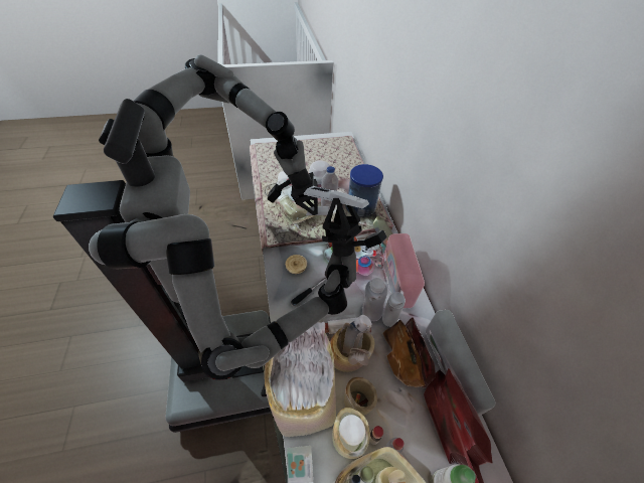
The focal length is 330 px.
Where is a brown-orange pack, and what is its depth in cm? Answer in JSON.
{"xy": [427, 364], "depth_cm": 85.9}
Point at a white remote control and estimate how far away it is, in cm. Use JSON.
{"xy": [311, 192], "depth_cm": 81.1}
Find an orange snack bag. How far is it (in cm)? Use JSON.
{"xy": [404, 367], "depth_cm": 88.2}
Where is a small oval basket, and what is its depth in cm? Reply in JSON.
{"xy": [356, 454], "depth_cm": 72.4}
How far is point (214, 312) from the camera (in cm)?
66.8
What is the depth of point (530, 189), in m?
0.633
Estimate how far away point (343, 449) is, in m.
0.728
